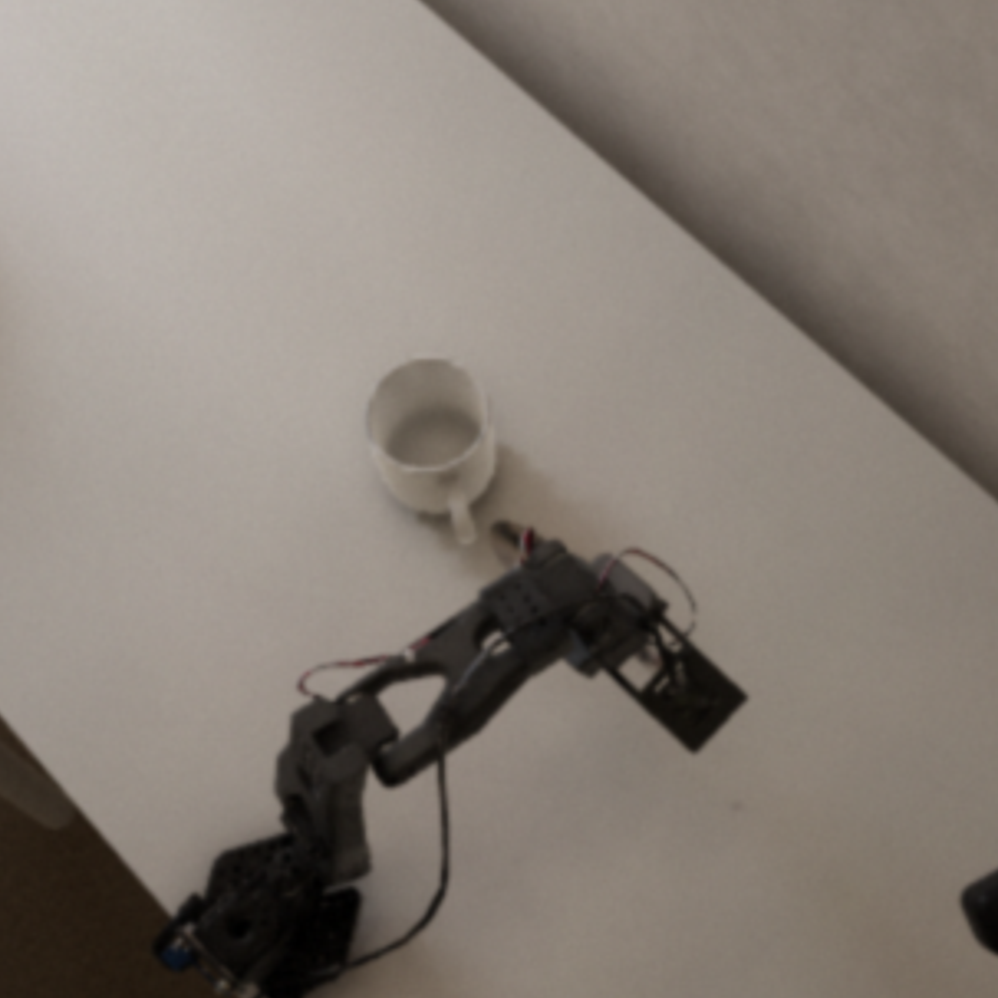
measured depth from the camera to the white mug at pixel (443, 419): 5 ft.
